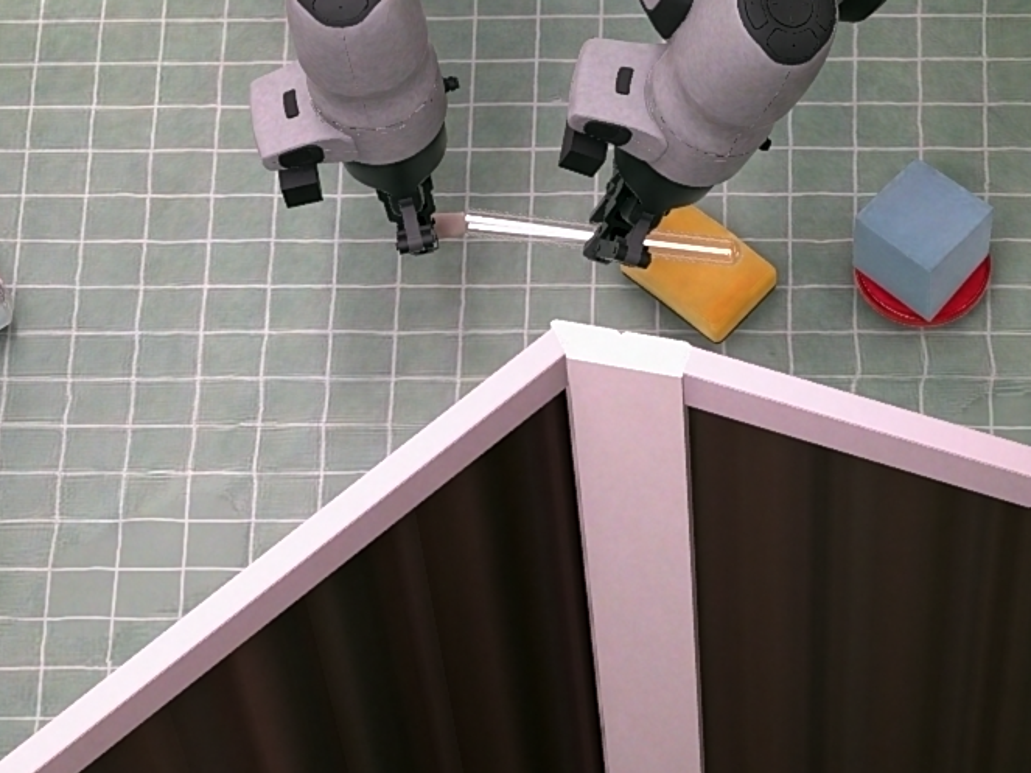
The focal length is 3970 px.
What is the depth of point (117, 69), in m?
3.016
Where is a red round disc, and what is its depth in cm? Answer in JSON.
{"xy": [960, 304], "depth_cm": 285.2}
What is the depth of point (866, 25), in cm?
298.0
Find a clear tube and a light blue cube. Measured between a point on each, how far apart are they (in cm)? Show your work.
Clear tube: at (504, 230), depth ≈ 281.0 cm
Light blue cube: at (893, 244), depth ≈ 280.0 cm
Gap across the image ≈ 27.4 cm
Depth gap = 281.0 − 280.0 = 1.0 cm
Total distance = √(gap across the image² + depth gap²) = √(27.4² + 1.0²) = 27.4 cm
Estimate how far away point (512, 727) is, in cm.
198.7
